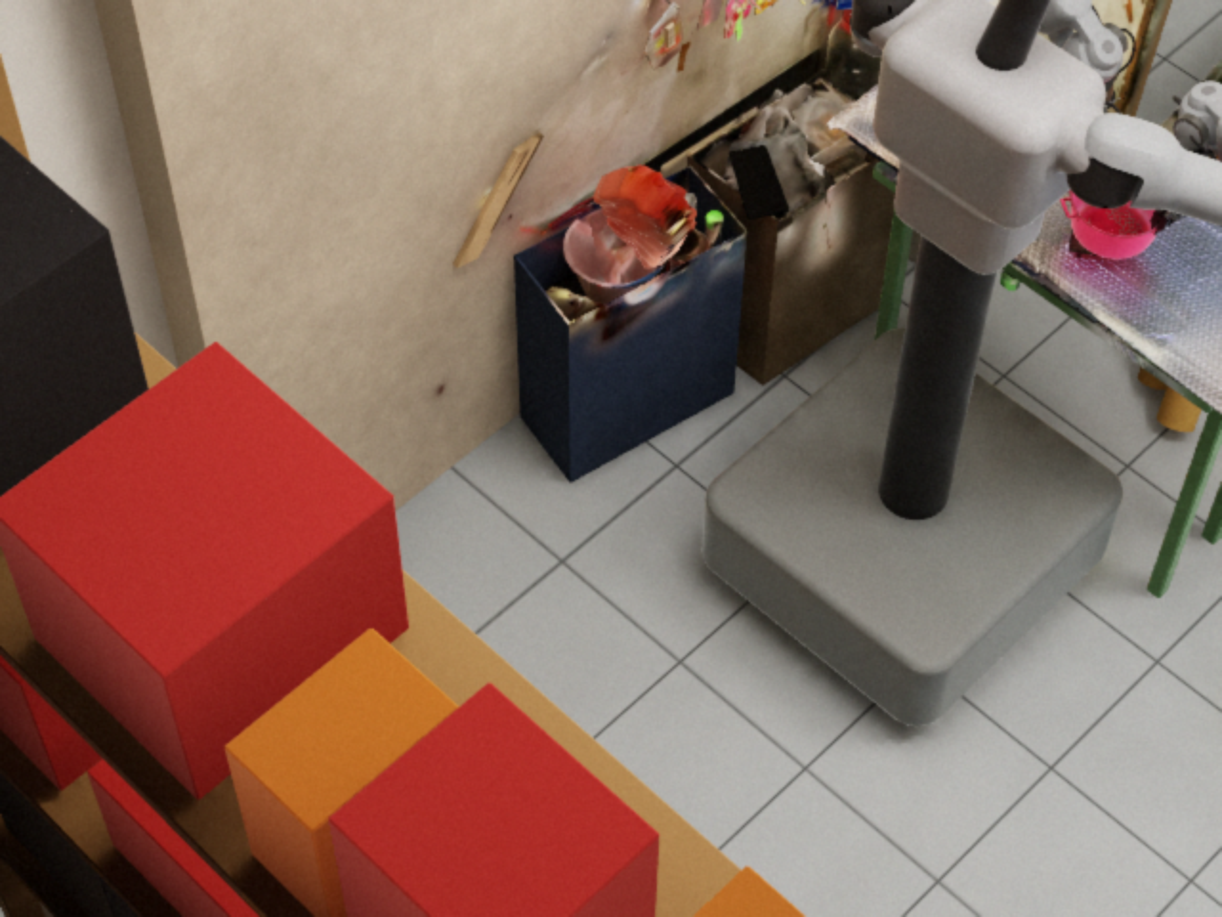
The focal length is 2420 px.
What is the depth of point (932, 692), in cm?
427.6
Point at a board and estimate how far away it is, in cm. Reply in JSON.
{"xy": [487, 222], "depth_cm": 427.9}
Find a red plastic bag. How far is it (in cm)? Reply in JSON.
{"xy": [631, 197], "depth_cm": 414.1}
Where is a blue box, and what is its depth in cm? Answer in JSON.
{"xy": [617, 402], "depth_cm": 463.5}
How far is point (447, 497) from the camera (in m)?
4.730
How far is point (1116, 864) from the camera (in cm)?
428.9
